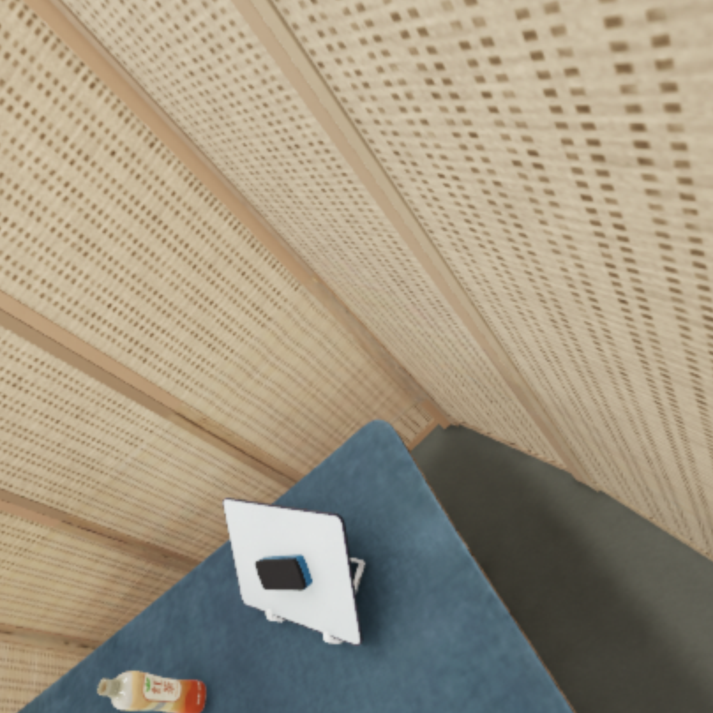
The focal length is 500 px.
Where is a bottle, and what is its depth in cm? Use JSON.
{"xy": [184, 703], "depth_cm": 95.1}
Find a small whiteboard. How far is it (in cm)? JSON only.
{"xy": [313, 535], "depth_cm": 80.8}
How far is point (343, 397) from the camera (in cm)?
153.4
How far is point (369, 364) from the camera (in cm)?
150.1
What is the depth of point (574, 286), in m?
0.555
